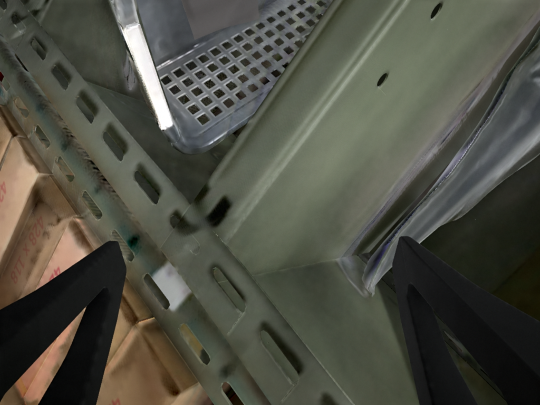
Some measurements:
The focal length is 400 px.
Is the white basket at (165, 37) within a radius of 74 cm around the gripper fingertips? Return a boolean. true
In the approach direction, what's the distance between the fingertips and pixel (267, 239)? approx. 8.9 cm
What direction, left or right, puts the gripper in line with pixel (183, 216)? left
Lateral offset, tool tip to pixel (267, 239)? right: 0.2 cm
